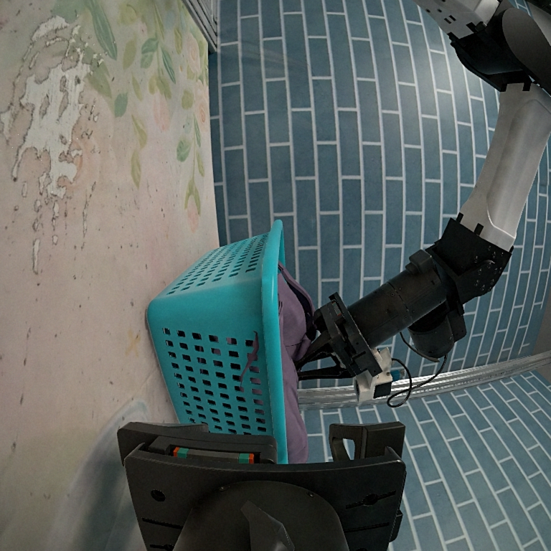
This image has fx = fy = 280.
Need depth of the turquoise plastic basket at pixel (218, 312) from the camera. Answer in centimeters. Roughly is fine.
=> 18 centimeters
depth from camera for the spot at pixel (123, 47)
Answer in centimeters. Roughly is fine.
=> 15 centimeters
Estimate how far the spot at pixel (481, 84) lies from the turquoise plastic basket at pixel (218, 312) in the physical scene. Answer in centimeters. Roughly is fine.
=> 66 centimeters
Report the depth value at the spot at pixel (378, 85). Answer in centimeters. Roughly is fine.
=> 41 centimeters
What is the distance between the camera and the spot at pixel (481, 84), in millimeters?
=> 383 millimeters
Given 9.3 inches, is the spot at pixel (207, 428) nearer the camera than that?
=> yes
